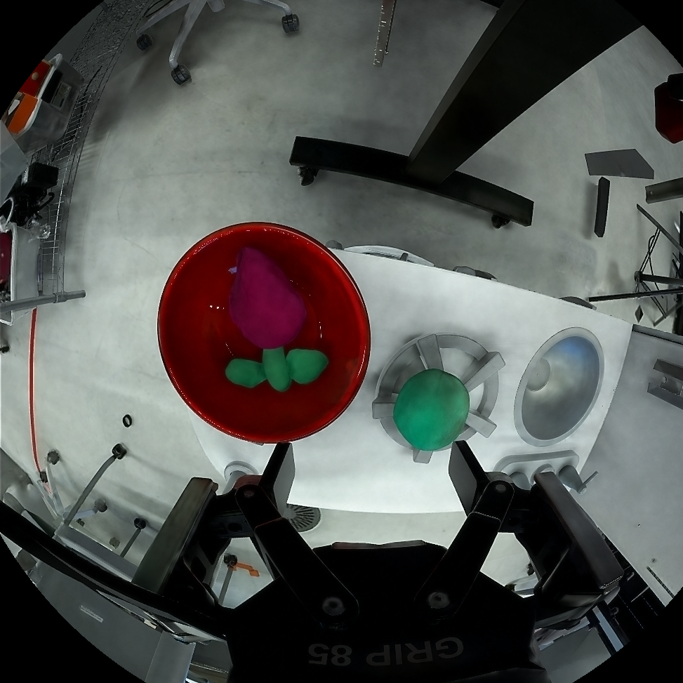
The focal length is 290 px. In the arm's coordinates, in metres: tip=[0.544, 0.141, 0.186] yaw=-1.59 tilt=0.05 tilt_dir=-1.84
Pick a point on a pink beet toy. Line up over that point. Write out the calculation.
Pink beet toy: pixel (275, 326)
Going straight down, the gripper lands at: (359, 370)
Offset right in the picture ~ -0.062 m
Offset up in the picture ~ 0.057 m
Picture right, in the arm's axes = (cos(yaw), sin(yaw)) = (cos(-1.59), sin(-1.59)) = (-0.019, -1.000)
Picture up, in the arm's axes = (-sin(yaw), cos(yaw)) = (1.000, -0.019)
Move = offset right * picture right + offset up * picture up = -0.062 * (-0.019, -1.000) + 0.057 * (1.000, -0.019) = (0.058, 0.061) m
Goal = tip + move = (0.544, 0.141) + (0.058, 0.061) = (0.602, 0.202) m
Length of the move = sqrt(0.058**2 + 0.061**2) = 0.084 m
Lined up before moving (within 0.02 m)? 0.084 >= 0.02, so no
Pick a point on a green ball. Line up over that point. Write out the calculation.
Green ball: pixel (440, 408)
Going straight down, the gripper lands at: (359, 370)
Offset right in the picture ~ 0.054 m
Offset up in the picture ~ -0.002 m
Picture right, in the arm's axes = (cos(yaw), sin(yaw)) = (cos(-1.59), sin(-1.59)) = (-0.019, -1.000)
Picture up, in the arm's axes = (-sin(yaw), cos(yaw)) = (1.000, -0.019)
Move = offset right * picture right + offset up * picture up = 0.054 * (-0.019, -1.000) + (-0.002) * (1.000, -0.019) = (-0.003, -0.054) m
Goal = tip + move = (0.544, 0.141) + (-0.003, -0.054) = (0.541, 0.087) m
Length of the move = sqrt((-0.003)**2 + (-0.054)**2) = 0.054 m
Lined up before moving (within 0.02 m)? 0.054 >= 0.02, so no
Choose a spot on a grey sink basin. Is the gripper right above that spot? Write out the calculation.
Grey sink basin: pixel (561, 410)
Going straight down, the gripper lands at: (359, 370)
Offset right in the picture ~ 0.299 m
Offset up in the picture ~ -0.091 m
Picture right, in the arm's axes = (cos(yaw), sin(yaw)) = (cos(-1.59), sin(-1.59)) = (-0.019, -1.000)
Picture up, in the arm's axes = (-sin(yaw), cos(yaw)) = (1.000, -0.019)
Move = offset right * picture right + offset up * picture up = 0.299 * (-0.019, -1.000) + (-0.091) * (1.000, -0.019) = (-0.097, -0.297) m
Goal = tip + move = (0.544, 0.141) + (-0.097, -0.297) = (0.447, -0.156) m
Length of the move = sqrt((-0.097)**2 + (-0.297)**2) = 0.312 m
Lined up (within 0.02 m)? 0.312 >= 0.02, so no
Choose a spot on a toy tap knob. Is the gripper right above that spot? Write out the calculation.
Toy tap knob: pixel (568, 480)
Going straight down, the gripper lands at: (359, 370)
Offset right in the picture ~ 0.286 m
Offset up in the picture ~ -0.167 m
Picture right, in the arm's axes = (cos(yaw), sin(yaw)) = (cos(-1.59), sin(-1.59)) = (-0.019, -1.000)
Picture up, in the arm's axes = (-sin(yaw), cos(yaw)) = (1.000, -0.019)
Move = offset right * picture right + offset up * picture up = 0.286 * (-0.019, -1.000) + (-0.167) * (1.000, -0.019) = (-0.172, -0.283) m
Goal = tip + move = (0.544, 0.141) + (-0.172, -0.283) = (0.372, -0.142) m
Length of the move = sqrt((-0.172)**2 + (-0.283)**2) = 0.331 m
Lined up (within 0.02 m)? 0.331 >= 0.02, so no
